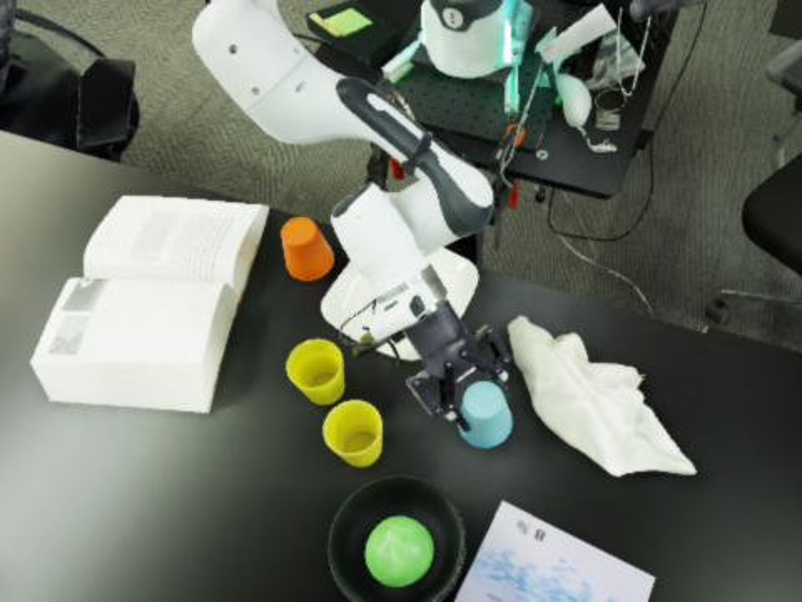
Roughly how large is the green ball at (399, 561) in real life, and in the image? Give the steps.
True span ~ 7.9 cm
Edges: (399, 517), (399, 586)
Span in pixels = 586 - 517 = 69 px
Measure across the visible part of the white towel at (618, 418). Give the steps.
True span ~ 31.4 cm
Edges: (511, 342), (695, 473)
Span in pixels = sqrt((695 - 511)**2 + (473 - 342)**2) = 226 px
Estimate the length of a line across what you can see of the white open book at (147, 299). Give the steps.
True span ~ 24.7 cm
Edges: (73, 277), (232, 325)
Span in pixels = sqrt((232 - 73)**2 + (325 - 277)**2) = 166 px
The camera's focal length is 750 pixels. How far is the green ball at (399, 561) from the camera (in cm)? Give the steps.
Distance from the camera = focal length * true span / span in pixels = 750 * 7.9 / 69 = 85.9 cm
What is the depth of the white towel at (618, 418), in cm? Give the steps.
Distance from the camera = focal length * true span / span in pixels = 750 * 31.4 / 226 = 104.2 cm
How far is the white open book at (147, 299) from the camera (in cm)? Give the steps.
Distance from the camera = focal length * true span / span in pixels = 750 * 24.7 / 166 = 111.6 cm
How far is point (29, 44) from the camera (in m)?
1.908
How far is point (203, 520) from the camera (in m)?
1.013
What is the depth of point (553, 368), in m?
1.040
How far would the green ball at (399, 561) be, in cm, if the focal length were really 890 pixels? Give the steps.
Distance from the camera = focal length * true span / span in pixels = 890 * 7.9 / 69 = 101.9 cm
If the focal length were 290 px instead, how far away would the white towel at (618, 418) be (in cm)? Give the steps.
Distance from the camera = focal length * true span / span in pixels = 290 * 31.4 / 226 = 40.3 cm
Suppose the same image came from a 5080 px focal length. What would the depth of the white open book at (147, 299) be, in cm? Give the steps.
Distance from the camera = focal length * true span / span in pixels = 5080 * 24.7 / 166 = 755.9 cm
